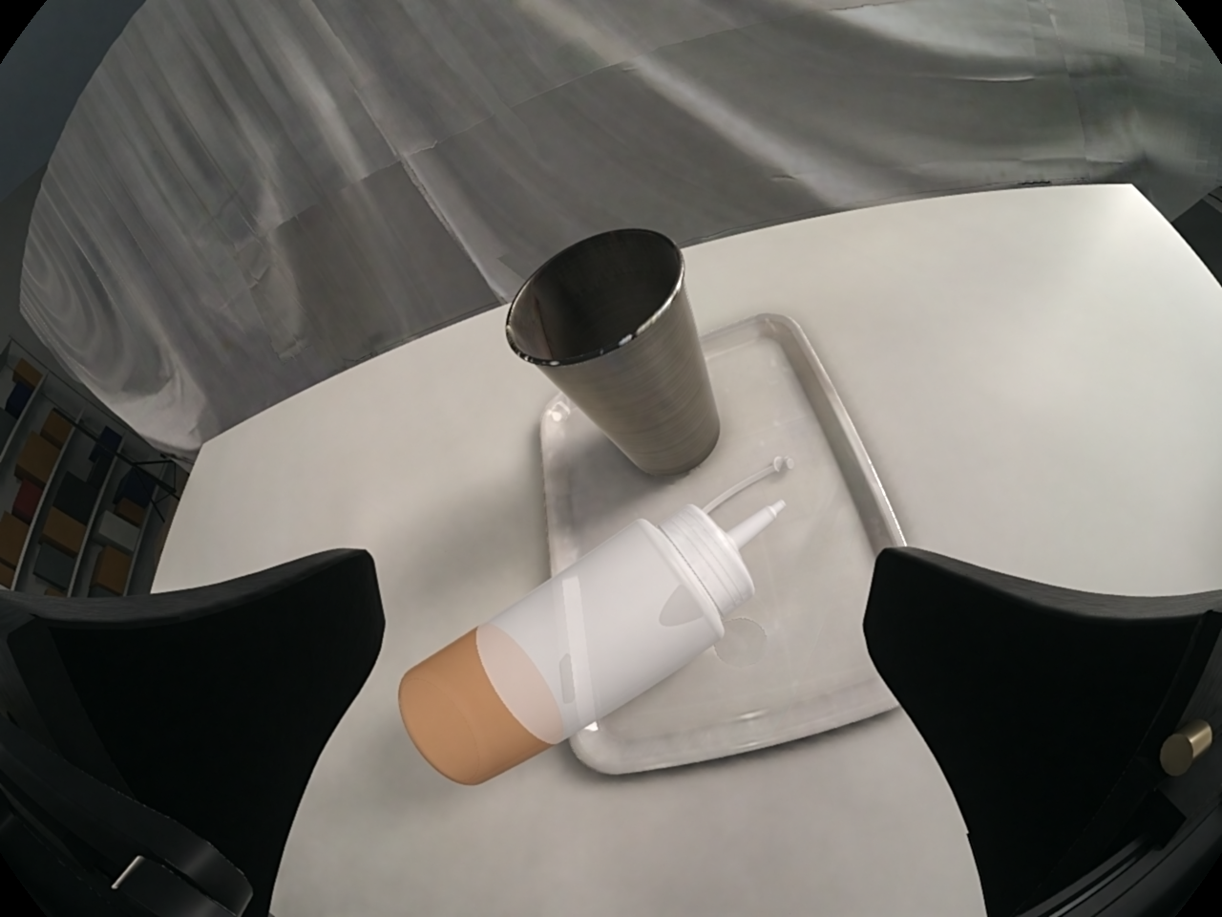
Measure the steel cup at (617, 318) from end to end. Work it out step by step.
Actual span ≈ 12.1 cm
Opposite edges: (551, 257), (717, 410)
Span in pixels = √((717 − 551)² + (410 − 257)²) = 226 px
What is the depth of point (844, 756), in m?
0.19
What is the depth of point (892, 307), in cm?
29.4
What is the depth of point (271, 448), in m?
0.56
